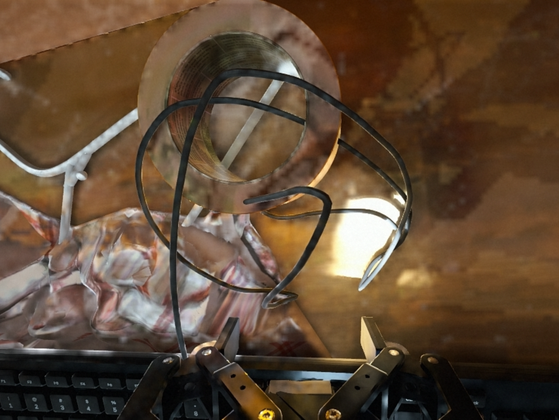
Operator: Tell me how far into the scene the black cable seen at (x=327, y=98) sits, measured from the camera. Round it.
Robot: 12 cm
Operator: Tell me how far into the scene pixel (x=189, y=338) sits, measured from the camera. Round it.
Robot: 20 cm
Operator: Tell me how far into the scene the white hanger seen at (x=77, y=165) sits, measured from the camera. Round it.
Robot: 23 cm
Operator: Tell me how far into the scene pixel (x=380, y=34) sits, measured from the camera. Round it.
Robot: 18 cm
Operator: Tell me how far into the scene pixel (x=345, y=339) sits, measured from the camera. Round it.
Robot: 21 cm
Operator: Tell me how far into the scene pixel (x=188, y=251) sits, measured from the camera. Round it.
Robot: 20 cm
